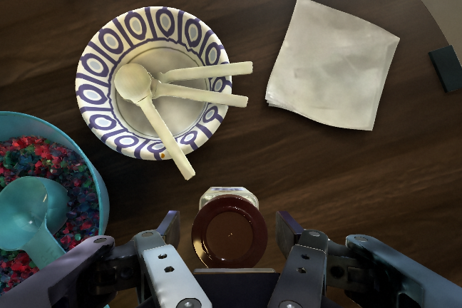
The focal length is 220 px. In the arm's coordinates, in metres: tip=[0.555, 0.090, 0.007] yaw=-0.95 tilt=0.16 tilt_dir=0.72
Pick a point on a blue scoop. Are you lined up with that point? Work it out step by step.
Blue scoop: pixel (36, 210)
Where the gripper would land: (227, 206)
Gap right in the image ≈ -0.185 m
Gap up in the image ≈ -0.001 m
Image right, in the arm's axes = (cos(yaw), sin(yaw)) = (cos(-0.95), sin(-0.95)) = (0.582, -0.813)
Image up, in the arm's axes = (-sin(yaw), cos(yaw)) = (0.813, 0.582)
Move = gap right · image right + gap up · image up = -0.185 · (0.582, -0.813) + (-0.001) · (0.813, 0.582) = (-0.108, 0.150) m
Goal = tip + move = (0.555, 0.090) + (-0.108, 0.150) = (0.447, 0.240) m
Distance to move = √((-0.108)² + 0.150²) = 0.185 m
Lined up (within 0.02 m)? 0.185 ≥ 0.02, so no
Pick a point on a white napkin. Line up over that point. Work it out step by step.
White napkin: pixel (334, 73)
Where the gripper would land: (227, 206)
Gap right in the image ≈ 0.114 m
Gap up in the image ≈ 0.142 m
Image right, in the arm's axes = (cos(yaw), sin(yaw)) = (cos(-0.95), sin(-0.95)) = (0.582, -0.813)
Image up, in the arm's axes = (-sin(yaw), cos(yaw)) = (0.813, 0.582)
Move = gap right · image right + gap up · image up = 0.114 · (0.582, -0.813) + 0.142 · (0.813, 0.582) = (0.182, -0.010) m
Goal = tip + move = (0.555, 0.090) + (0.182, -0.010) = (0.737, 0.080) m
Distance to move = √(0.182² + (-0.010)²) = 0.182 m
Lined up already (within 0.02 m)? 0.182 ≥ 0.02, so no
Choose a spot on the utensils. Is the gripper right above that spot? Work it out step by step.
Utensils: pixel (137, 78)
Where the gripper would land: (227, 206)
Gap right in the image ≈ -0.095 m
Gap up in the image ≈ 0.135 m
Image right, in the arm's axes = (cos(yaw), sin(yaw)) = (cos(-0.95), sin(-0.95)) = (0.582, -0.813)
Image up, in the arm's axes = (-sin(yaw), cos(yaw)) = (0.813, 0.582)
Move = gap right · image right + gap up · image up = -0.095 · (0.582, -0.813) + 0.135 · (0.813, 0.582) = (0.054, 0.156) m
Goal = tip + move = (0.555, 0.090) + (0.054, 0.156) = (0.609, 0.246) m
Distance to move = √(0.054² + 0.156²) = 0.165 m
Lined up (within 0.02 m)? 0.165 ≥ 0.02, so no
